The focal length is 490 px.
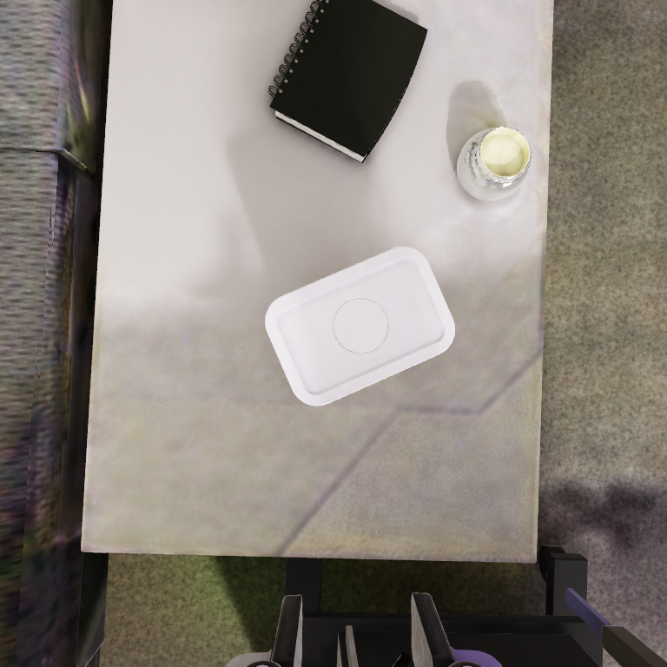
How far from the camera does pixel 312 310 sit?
1.447 feet

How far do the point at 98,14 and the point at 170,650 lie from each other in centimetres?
118.1

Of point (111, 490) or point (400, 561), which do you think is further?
point (400, 561)

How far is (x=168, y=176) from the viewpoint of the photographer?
0.599 meters

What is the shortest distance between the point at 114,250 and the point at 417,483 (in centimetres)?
46.5

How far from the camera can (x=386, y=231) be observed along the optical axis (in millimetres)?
610

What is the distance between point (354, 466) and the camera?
60.0 cm

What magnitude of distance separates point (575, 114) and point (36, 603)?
4.343ft

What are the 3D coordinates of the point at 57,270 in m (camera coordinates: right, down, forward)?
(-0.370, -0.084, 0.658)

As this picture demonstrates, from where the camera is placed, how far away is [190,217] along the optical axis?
23.60 inches

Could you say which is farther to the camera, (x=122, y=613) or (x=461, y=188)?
(x=122, y=613)

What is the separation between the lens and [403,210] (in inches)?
24.10

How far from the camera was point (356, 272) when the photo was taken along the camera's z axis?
0.441 meters

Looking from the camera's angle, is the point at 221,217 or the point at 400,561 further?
the point at 400,561

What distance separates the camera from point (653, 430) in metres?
1.077

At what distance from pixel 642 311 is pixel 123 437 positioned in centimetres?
107.0

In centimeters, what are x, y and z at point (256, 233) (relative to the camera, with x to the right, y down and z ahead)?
(-9.4, -12.3, 60.3)
